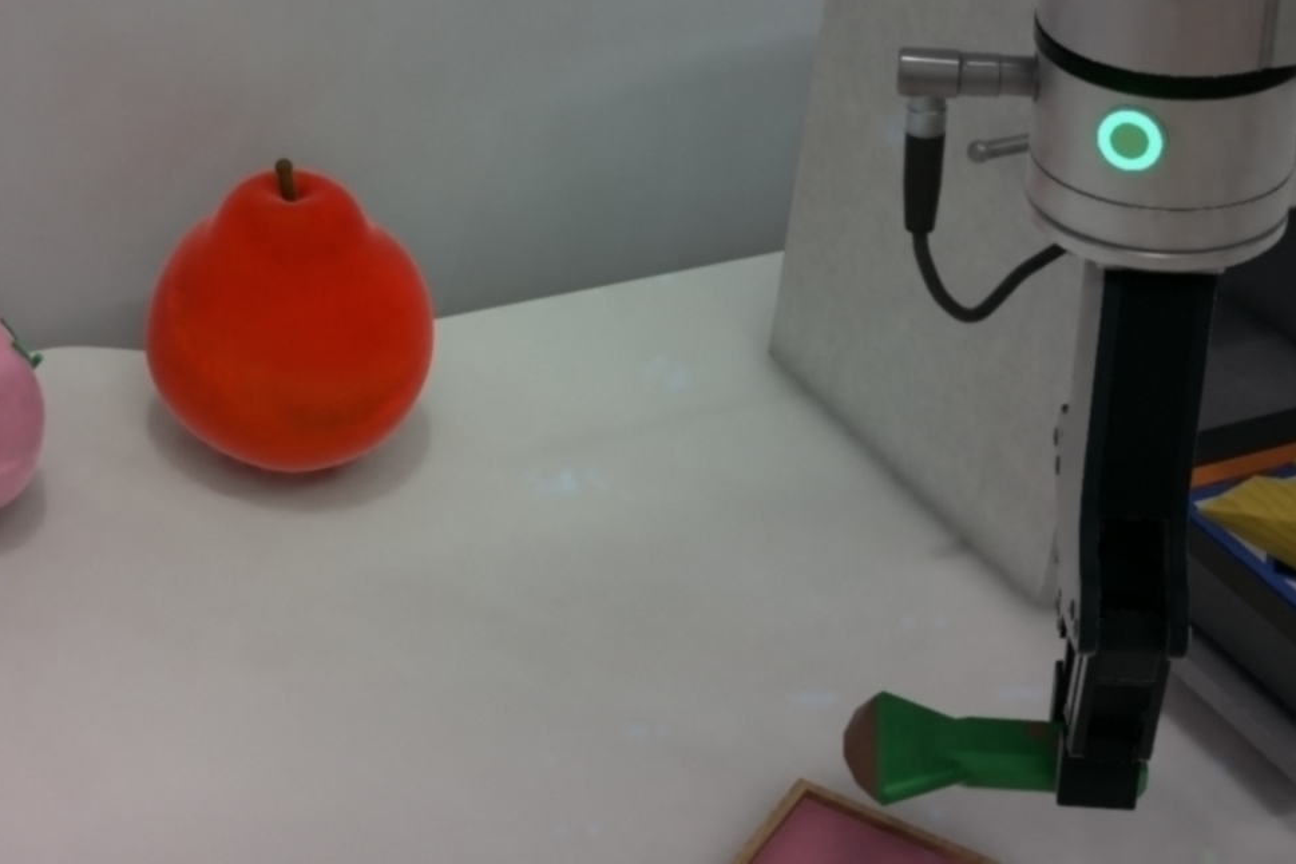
The red fruit near (260, 312) — how wide is it in reality? Answer: Looks like 8.3 cm.
quick check: the green toy or the red fruit near (260, 312) closer to cam? Answer: The green toy, it seems.
